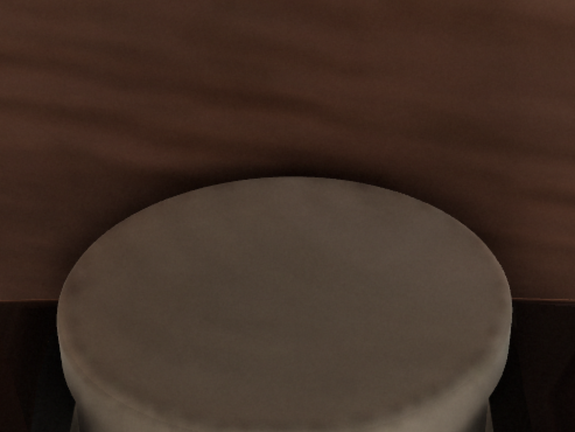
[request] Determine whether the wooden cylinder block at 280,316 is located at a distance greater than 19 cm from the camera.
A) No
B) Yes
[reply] A) No
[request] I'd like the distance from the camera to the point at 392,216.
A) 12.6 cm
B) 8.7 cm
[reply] B) 8.7 cm
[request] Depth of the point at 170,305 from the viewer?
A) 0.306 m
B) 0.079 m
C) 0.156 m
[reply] B) 0.079 m
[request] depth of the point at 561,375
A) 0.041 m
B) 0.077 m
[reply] B) 0.077 m
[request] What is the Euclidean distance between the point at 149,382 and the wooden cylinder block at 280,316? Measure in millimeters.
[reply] 10 mm
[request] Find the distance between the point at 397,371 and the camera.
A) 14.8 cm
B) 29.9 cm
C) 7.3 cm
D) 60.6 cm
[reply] C) 7.3 cm
